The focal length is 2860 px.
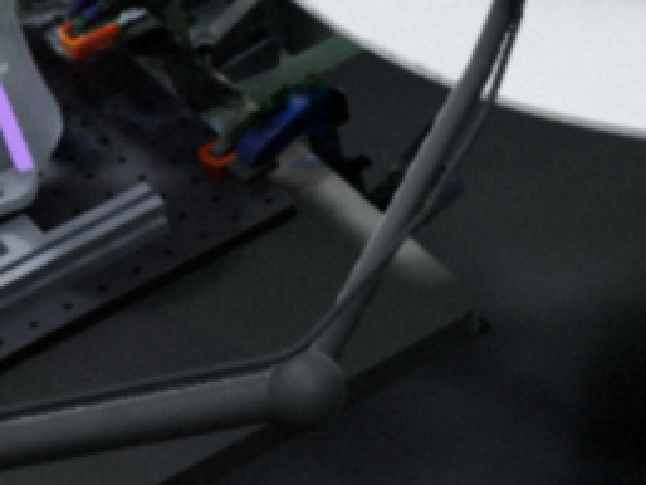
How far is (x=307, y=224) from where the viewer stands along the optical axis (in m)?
1.851

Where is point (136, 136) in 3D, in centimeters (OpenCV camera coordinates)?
(-12.5, -7.1, 192.0)

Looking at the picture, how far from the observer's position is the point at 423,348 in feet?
5.789

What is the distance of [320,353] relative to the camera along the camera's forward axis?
1.343m

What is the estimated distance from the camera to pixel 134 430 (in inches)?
53.08

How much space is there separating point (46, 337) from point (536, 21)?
367 millimetres

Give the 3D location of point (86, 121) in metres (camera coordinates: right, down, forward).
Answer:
(-0.160, -0.082, 1.939)

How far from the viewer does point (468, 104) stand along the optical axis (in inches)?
58.36

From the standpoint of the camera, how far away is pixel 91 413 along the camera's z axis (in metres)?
1.357

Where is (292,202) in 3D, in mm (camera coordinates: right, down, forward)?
(-19, -26, 1850)

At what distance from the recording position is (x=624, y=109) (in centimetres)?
173.3

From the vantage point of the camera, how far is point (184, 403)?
4.400 ft

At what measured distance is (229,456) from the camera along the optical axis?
1.714 meters
